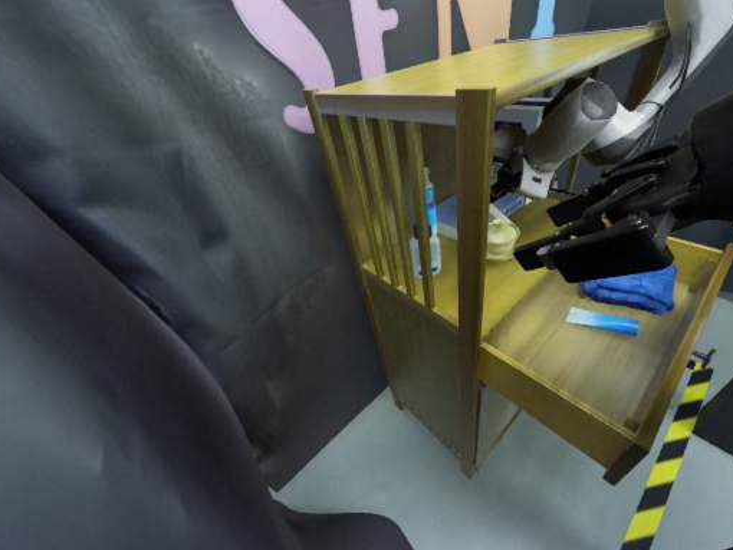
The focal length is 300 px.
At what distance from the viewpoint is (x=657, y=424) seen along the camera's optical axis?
0.330m

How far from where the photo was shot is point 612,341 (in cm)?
54.4

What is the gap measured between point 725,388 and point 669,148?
1.203 meters

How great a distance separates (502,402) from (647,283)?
0.452 meters

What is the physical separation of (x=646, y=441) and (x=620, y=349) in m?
0.280

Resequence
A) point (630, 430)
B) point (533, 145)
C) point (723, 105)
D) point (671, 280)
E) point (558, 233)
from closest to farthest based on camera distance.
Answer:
point (723, 105) → point (558, 233) → point (630, 430) → point (533, 145) → point (671, 280)

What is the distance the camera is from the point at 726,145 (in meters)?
0.110

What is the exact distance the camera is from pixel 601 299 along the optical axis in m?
0.609

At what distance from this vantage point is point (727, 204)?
115 millimetres

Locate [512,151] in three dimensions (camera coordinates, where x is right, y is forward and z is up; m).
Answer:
(0.352, 0.567, 0.258)

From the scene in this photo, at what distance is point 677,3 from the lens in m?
0.381

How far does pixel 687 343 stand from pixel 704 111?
494 mm

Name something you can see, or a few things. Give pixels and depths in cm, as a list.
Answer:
- blue white squeeze tube (587, 316): 58.8 cm

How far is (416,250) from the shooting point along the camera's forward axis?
24.08 inches

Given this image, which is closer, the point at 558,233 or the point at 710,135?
the point at 710,135

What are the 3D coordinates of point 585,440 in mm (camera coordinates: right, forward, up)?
(384, 412, -265)

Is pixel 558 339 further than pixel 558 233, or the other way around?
pixel 558 339

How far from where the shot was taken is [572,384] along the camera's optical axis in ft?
1.666
